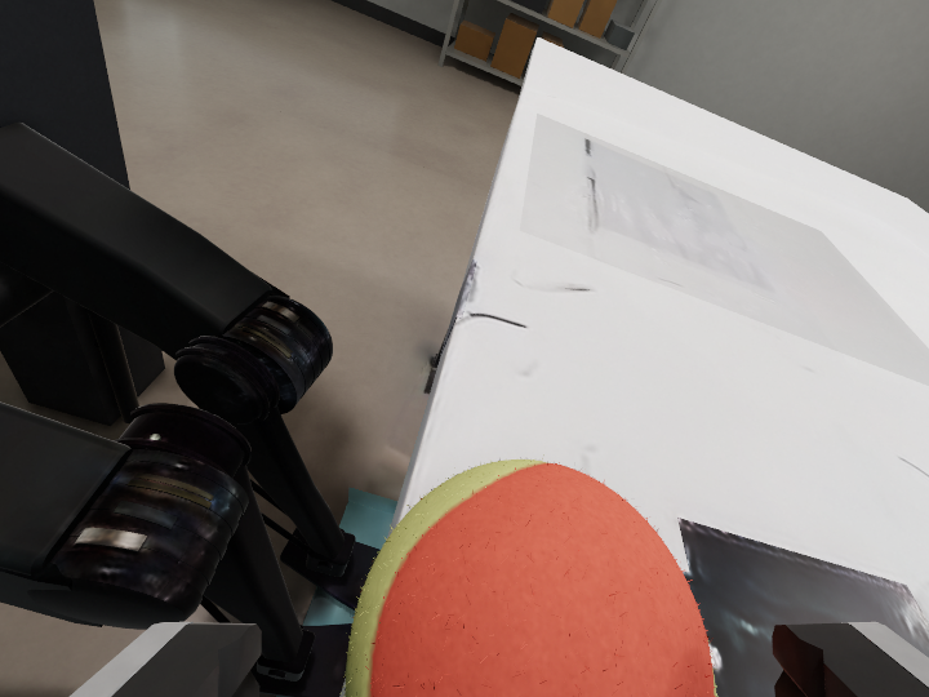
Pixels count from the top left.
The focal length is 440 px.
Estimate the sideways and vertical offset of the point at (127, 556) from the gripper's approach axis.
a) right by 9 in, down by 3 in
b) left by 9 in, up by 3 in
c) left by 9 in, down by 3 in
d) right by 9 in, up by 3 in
c) left by 9 in, down by 3 in

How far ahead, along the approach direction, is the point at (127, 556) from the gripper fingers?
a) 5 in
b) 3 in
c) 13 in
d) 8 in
d) 8 in

